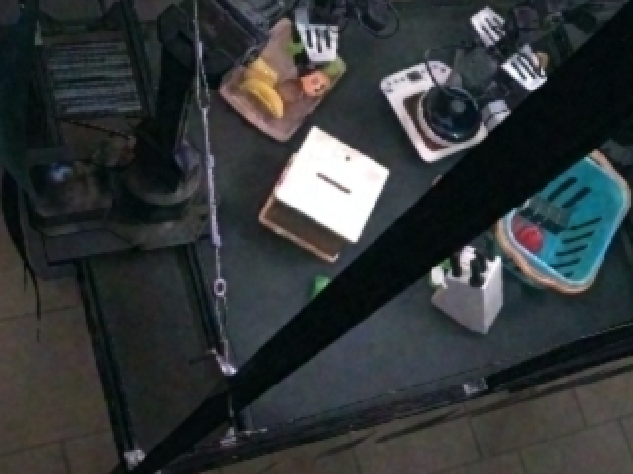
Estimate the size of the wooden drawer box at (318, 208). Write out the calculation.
Real span ≈ 17.9 cm
Edges: (298, 243), (352, 149)
Span in the image = √((352 − 298)² + (243 − 149)²) = 108 px
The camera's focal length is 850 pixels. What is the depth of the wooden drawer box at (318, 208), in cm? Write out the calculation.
Depth = focal length × real span / span in the image = 850 × 17.9 / 108 = 140.9 cm
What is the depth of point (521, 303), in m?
1.528
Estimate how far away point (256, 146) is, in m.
1.466
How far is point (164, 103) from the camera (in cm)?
107.9
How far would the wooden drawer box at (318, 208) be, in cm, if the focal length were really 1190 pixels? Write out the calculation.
Depth = focal length × real span / span in the image = 1190 × 17.9 / 108 = 197.2 cm
